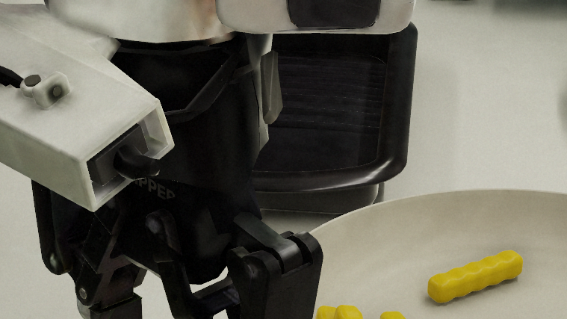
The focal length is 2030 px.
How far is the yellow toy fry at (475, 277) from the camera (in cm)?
98.0
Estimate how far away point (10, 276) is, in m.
1.015
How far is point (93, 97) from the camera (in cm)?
62.8
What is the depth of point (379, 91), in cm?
120.9
